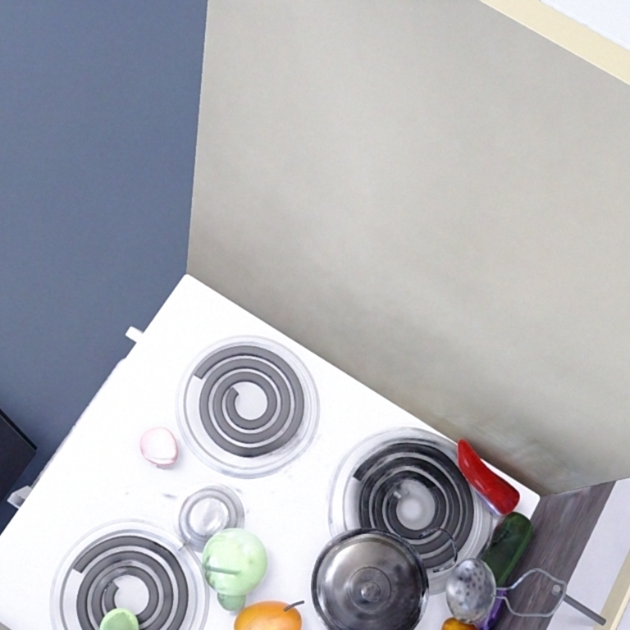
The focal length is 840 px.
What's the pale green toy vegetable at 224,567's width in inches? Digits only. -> 2.1
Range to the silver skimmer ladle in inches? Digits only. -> 26.0
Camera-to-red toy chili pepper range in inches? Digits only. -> 27.7
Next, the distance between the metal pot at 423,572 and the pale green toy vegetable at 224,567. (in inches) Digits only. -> 6.2
